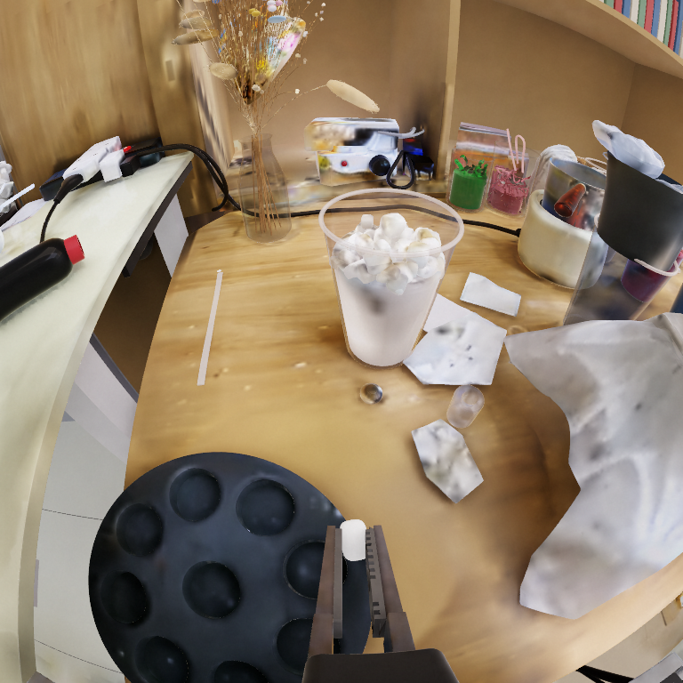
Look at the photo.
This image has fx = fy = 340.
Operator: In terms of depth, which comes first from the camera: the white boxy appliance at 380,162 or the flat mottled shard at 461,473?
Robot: The flat mottled shard is the nearer one.
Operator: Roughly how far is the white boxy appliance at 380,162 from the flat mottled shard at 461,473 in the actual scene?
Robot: That's roughly 44.6 cm.
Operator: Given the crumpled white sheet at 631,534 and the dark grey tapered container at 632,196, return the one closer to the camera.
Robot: The nearer one is the crumpled white sheet.
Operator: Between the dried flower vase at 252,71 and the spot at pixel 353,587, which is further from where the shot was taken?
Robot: The farther one is the dried flower vase at 252,71.
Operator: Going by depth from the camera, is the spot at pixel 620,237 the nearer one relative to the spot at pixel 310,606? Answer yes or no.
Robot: No.
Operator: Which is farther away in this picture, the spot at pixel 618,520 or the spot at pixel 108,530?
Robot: The spot at pixel 108,530 is deeper.
